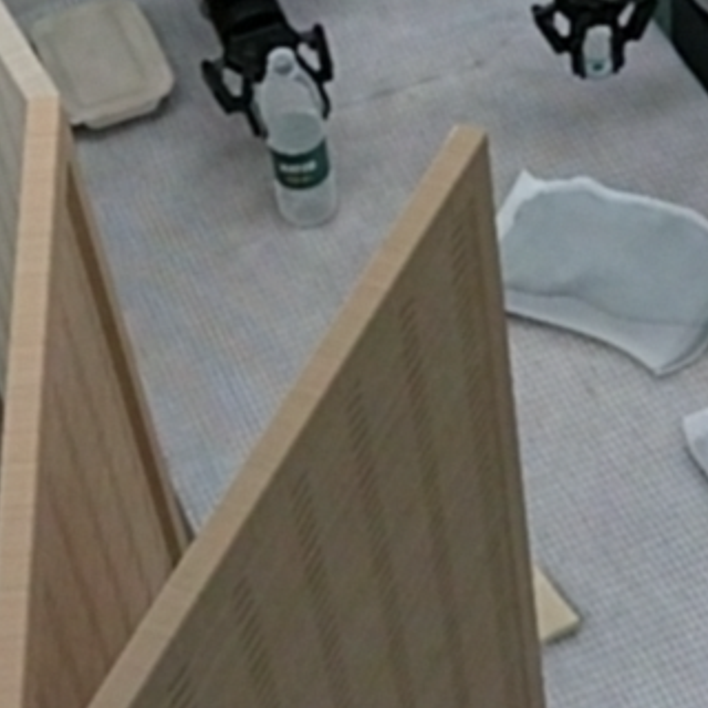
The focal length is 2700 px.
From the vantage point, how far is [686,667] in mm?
2462

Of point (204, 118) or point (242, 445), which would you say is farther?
point (204, 118)

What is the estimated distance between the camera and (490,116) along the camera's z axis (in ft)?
9.697

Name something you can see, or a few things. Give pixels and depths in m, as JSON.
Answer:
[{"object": "translucent white pouch", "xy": [675, 282], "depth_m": 2.686}, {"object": "clear water bottle", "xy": [288, 118], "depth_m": 2.751}]

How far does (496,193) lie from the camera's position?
2878 millimetres

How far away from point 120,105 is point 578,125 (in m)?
0.501

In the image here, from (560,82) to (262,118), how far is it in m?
0.383

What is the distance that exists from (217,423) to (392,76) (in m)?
0.517

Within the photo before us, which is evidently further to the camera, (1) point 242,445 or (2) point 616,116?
(2) point 616,116

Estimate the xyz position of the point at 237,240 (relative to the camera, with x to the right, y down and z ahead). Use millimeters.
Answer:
(-123, -121, 2871)

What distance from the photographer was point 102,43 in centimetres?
304.4

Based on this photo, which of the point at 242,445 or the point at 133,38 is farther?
the point at 133,38

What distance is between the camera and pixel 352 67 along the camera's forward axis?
3.028 m

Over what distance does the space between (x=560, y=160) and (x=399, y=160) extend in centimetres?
17.6

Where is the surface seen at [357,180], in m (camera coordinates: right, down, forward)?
(0.003, -0.187, 2.912)

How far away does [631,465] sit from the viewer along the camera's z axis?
2.620 m

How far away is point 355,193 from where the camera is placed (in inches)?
114.13

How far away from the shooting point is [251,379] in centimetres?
274.3
